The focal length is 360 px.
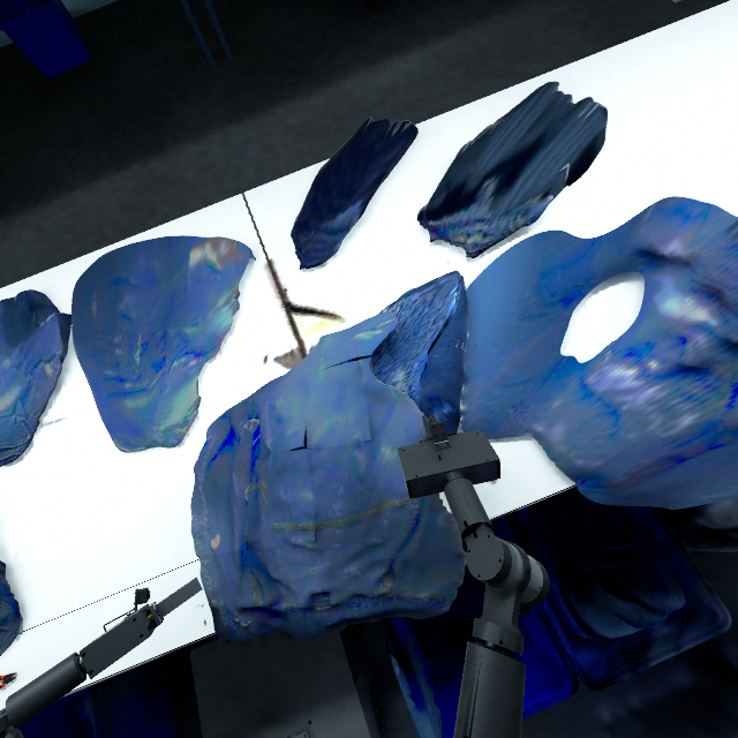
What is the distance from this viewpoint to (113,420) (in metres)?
1.031

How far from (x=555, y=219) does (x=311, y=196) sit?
30.60 inches

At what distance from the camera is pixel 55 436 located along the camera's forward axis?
1.073 metres

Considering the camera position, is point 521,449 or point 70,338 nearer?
point 521,449

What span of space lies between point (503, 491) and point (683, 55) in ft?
5.479

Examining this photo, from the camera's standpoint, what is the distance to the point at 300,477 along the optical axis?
75.0 centimetres

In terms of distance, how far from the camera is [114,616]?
88.1cm

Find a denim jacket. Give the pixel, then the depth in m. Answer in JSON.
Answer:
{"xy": [324, 578], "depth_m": 0.693}

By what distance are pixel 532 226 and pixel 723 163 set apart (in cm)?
61.5

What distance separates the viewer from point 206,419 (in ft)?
3.382

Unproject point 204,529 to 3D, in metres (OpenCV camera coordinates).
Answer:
(-0.344, 0.337, 0.756)

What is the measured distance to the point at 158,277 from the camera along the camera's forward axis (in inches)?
45.63

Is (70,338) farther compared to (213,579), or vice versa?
(70,338)

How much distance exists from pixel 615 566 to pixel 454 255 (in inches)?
43.70

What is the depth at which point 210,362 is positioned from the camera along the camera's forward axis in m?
1.094

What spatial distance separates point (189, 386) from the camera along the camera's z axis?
3.445 feet

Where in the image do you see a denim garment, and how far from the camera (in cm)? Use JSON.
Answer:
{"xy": [141, 344], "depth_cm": 109.6}

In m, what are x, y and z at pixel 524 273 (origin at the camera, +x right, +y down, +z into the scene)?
(0.437, -0.268, 1.018)

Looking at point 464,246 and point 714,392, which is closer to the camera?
point 714,392
